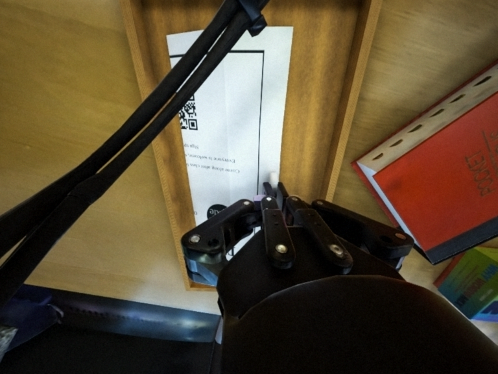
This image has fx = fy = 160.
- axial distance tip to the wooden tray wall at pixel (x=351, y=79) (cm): 1.0
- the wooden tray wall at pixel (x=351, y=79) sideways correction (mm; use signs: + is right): 67
